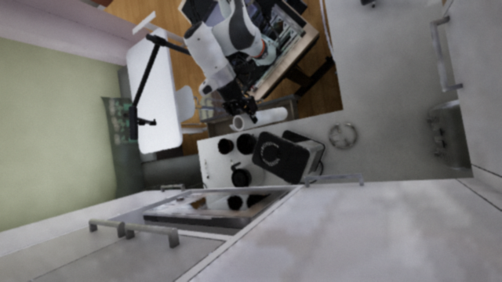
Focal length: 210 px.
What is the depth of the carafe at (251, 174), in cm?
137.5
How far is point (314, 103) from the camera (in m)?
2.080
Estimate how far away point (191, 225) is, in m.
0.622
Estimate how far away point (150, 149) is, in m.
2.335
